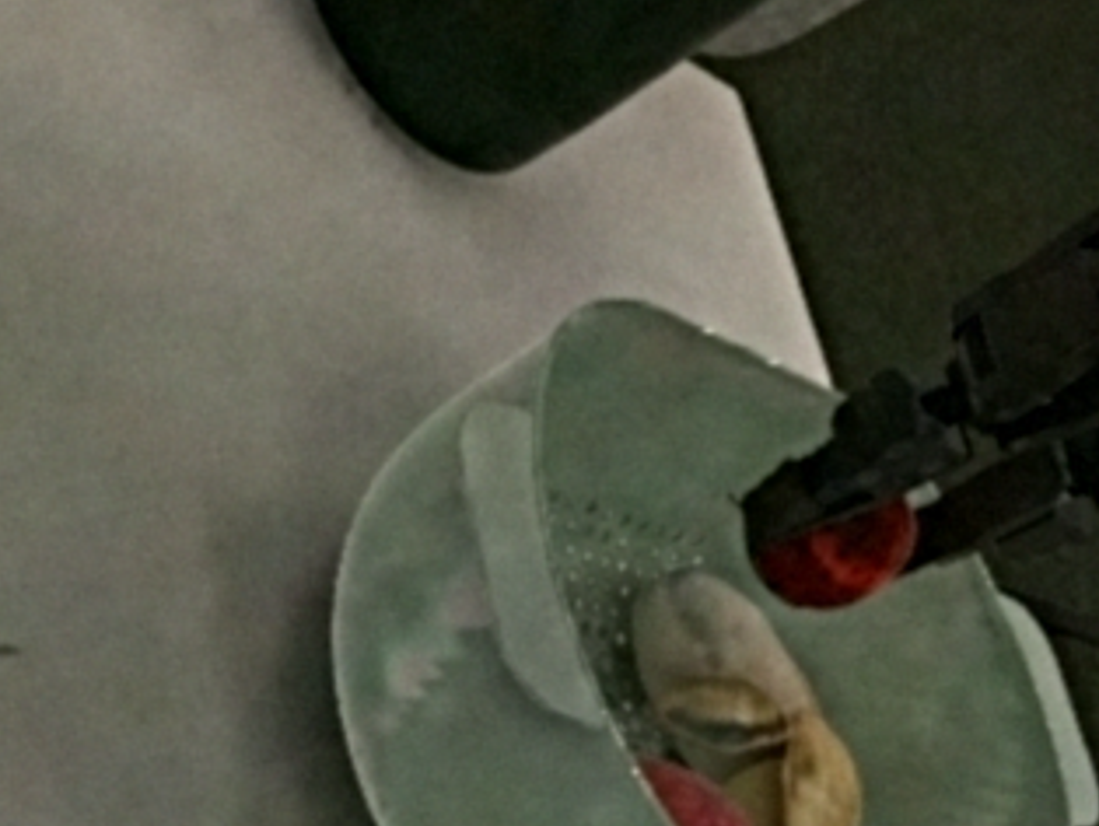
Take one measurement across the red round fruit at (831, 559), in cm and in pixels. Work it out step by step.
Real span ≈ 4.1 cm
Endpoints: (753, 572), (909, 547)
Span in the image = √((909 − 753)² + (572 − 547)²) = 158 px
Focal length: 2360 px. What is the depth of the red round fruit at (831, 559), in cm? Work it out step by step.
Depth = focal length × real span / span in the image = 2360 × 4.1 / 158 = 61.2 cm
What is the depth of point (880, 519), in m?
0.60
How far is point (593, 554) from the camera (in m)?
0.70
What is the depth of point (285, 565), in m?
0.59
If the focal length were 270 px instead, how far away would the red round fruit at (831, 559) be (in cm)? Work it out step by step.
Depth = focal length × real span / span in the image = 270 × 4.1 / 158 = 7.0 cm
